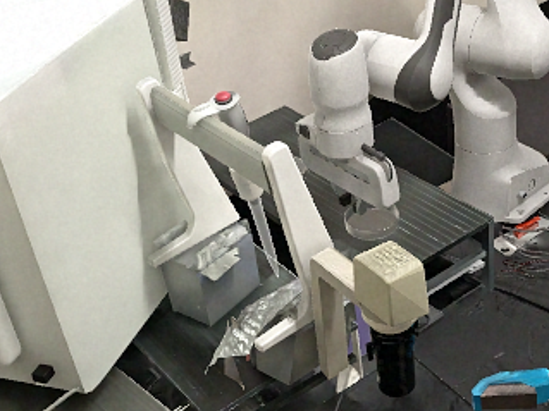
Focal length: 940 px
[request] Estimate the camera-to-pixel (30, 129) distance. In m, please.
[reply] about 1.10 m
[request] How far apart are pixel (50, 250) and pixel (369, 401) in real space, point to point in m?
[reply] about 0.44 m
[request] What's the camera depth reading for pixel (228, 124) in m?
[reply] about 1.18 m
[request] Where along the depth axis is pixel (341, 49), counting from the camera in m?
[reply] about 1.34 m
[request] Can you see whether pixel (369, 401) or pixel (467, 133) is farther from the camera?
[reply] pixel (467, 133)
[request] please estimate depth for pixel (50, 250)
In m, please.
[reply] about 1.16 m
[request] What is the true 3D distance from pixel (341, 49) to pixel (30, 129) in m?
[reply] about 0.47 m
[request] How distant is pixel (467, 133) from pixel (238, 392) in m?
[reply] about 0.66 m
